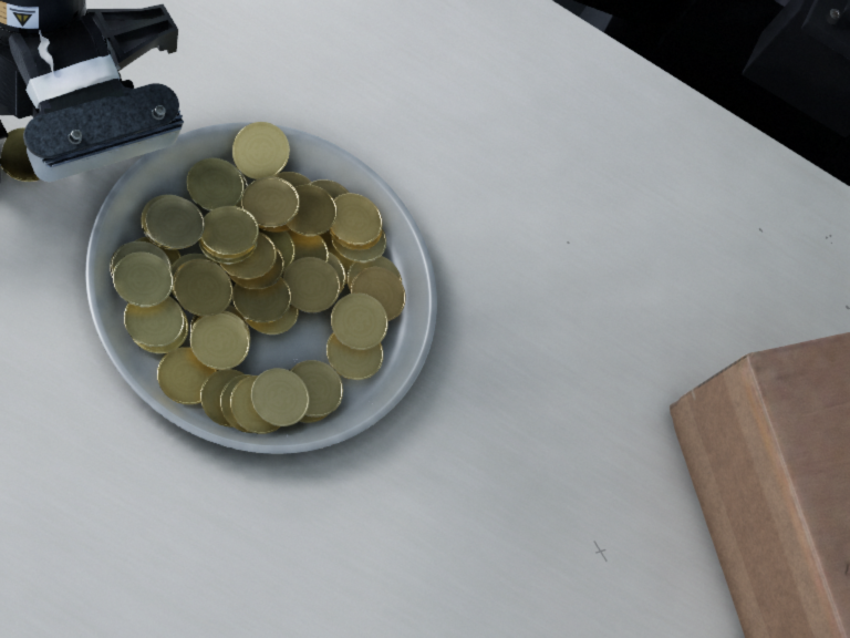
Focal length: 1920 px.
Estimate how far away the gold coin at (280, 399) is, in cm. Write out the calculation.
Actual size ≈ 3.4 cm
Edges: (280, 367), (280, 426)
Size in the image = 426 - 367 = 59 px
Depth = focal length · actual size / size in the image = 1920 · 3.4 / 59 = 110.6 cm
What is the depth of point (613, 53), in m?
1.23
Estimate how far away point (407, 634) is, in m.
1.05
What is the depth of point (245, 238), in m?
1.09
